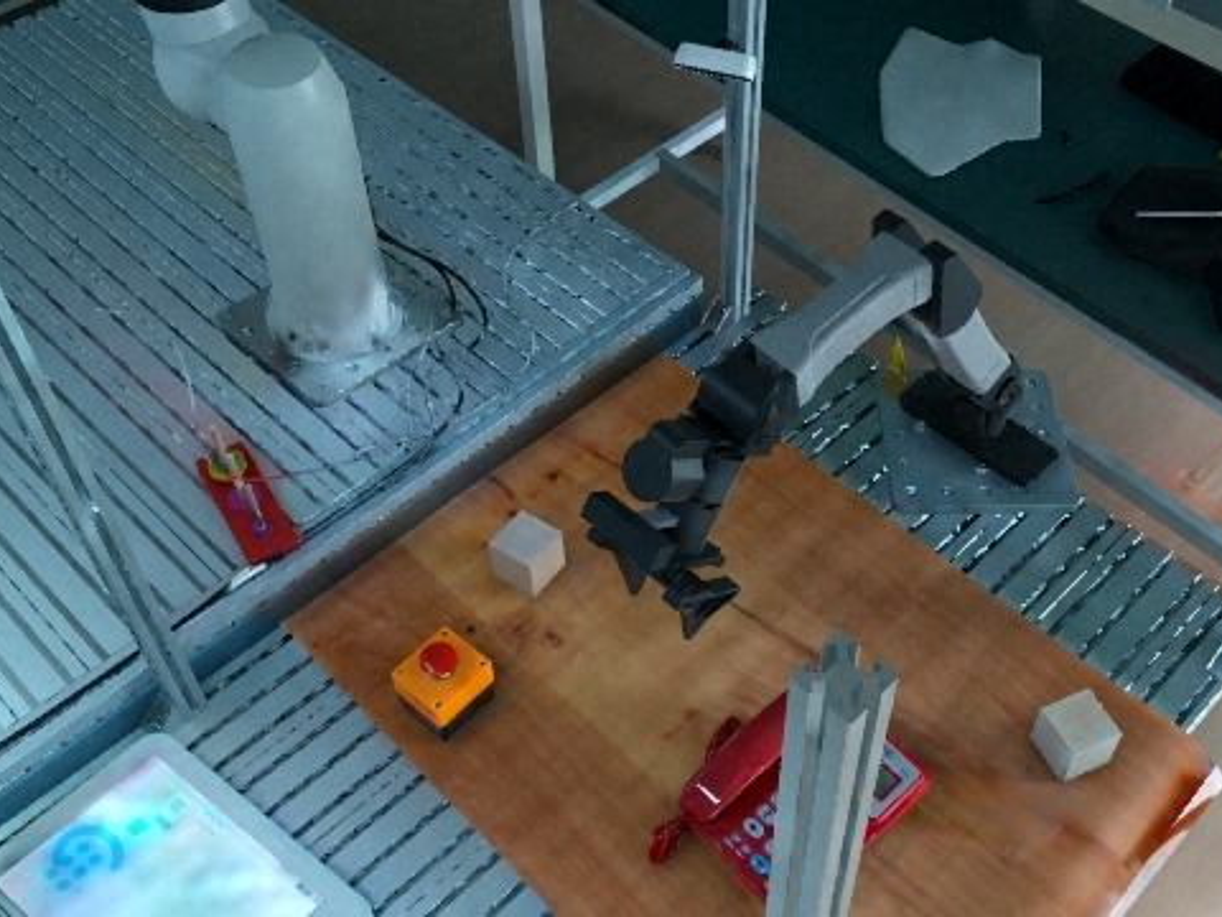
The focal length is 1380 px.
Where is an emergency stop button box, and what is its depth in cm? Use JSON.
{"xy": [454, 696], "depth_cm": 140.9}
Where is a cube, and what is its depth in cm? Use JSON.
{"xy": [512, 551], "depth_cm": 153.3}
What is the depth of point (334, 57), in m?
2.135
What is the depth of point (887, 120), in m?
2.150
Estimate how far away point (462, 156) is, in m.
1.977
